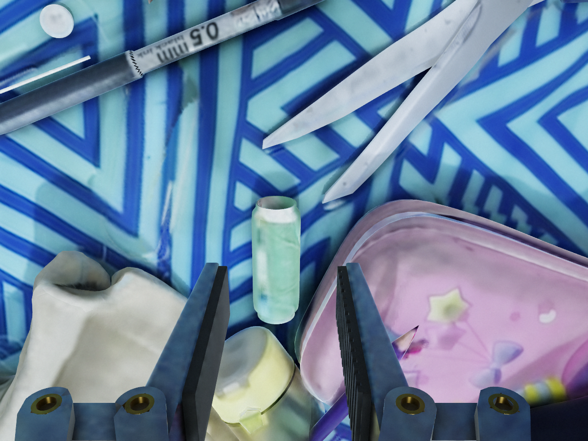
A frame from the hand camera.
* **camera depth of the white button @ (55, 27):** 19 centimetres.
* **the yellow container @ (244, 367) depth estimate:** 23 centimetres.
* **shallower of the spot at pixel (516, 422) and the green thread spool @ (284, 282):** The spot at pixel (516, 422).
